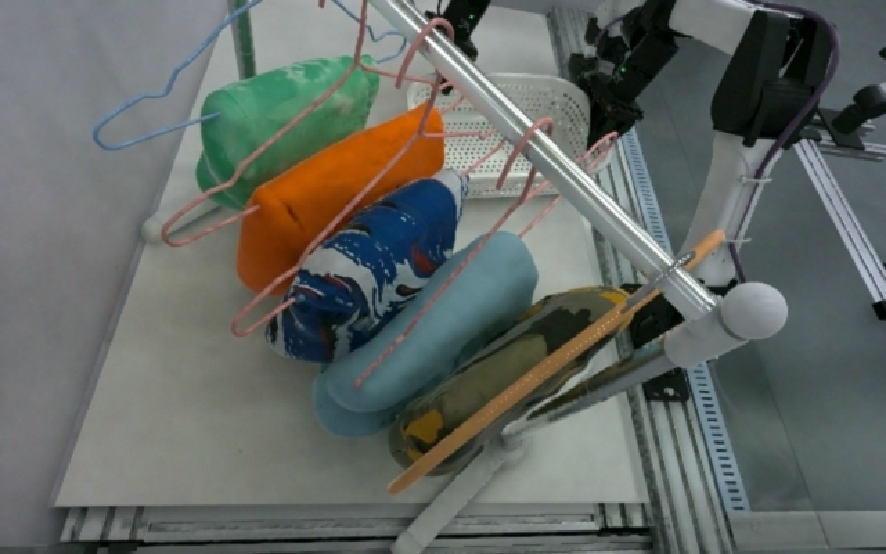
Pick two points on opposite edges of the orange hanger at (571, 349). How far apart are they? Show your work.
Physical size ≈ 35.4 cm
Opposite edges: (388, 491), (723, 232)
Apparent size = √((723 − 388)² + (491 − 232)²) = 423 px
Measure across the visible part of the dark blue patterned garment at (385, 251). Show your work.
Physical size ≈ 29.2 cm
Opposite edges: (282, 355), (460, 177)
Apparent size = √((460 − 282)² + (355 − 177)²) = 252 px
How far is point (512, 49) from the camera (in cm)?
107.4
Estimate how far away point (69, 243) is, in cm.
52.2
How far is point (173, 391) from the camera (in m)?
0.588
